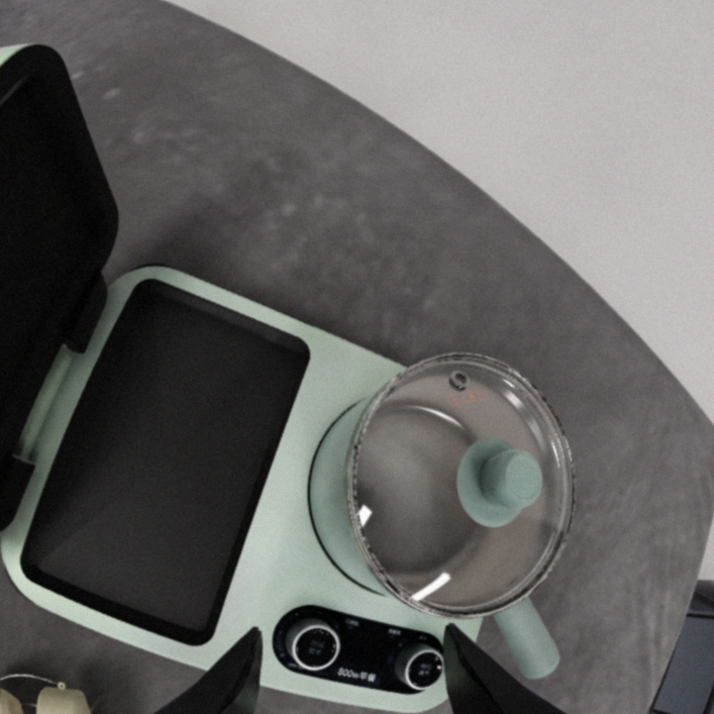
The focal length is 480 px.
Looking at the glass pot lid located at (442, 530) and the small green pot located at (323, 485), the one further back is the small green pot.
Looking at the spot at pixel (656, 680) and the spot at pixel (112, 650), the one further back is the spot at pixel (656, 680).
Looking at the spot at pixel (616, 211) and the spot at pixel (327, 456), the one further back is the spot at pixel (616, 211).
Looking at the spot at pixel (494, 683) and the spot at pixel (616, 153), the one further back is the spot at pixel (616, 153).
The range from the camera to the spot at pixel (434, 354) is 45.0 cm.
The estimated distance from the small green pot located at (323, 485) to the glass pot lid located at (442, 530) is 8.4 cm.
